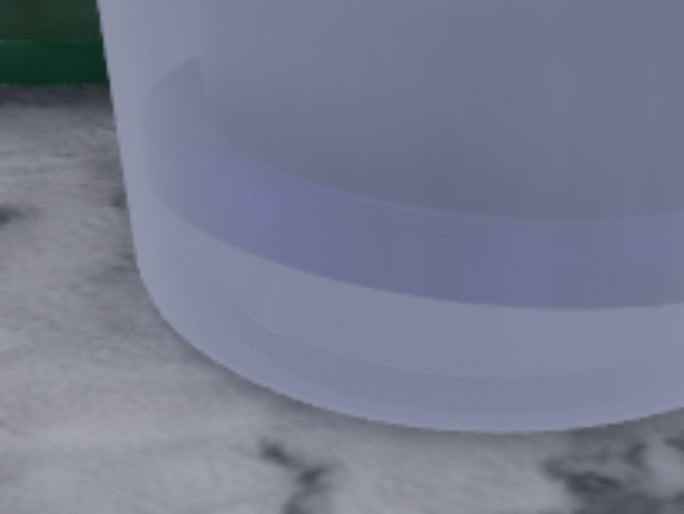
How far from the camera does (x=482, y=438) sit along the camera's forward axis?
197 mm

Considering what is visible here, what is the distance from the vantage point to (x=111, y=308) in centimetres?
22.1

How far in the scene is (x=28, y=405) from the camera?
203mm

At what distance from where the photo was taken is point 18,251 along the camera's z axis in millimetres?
233

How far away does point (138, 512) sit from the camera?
0.19 meters

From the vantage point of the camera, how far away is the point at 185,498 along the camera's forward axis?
0.19 meters

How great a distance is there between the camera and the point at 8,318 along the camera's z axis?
0.22 meters
